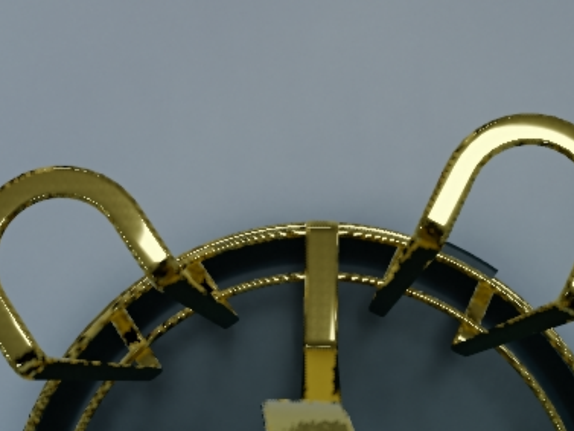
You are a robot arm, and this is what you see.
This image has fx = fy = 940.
- How far apart are the spot at [110, 40] and the spot at [434, 375] in real space, point to point? Roughly is fine.
- 17 cm
- nearer the camera? the spot at [291, 415] or the spot at [434, 375]
- the spot at [291, 415]
- Please report the distance between the lens and the spot at [37, 323]. Roughly is fine.
- 34 cm
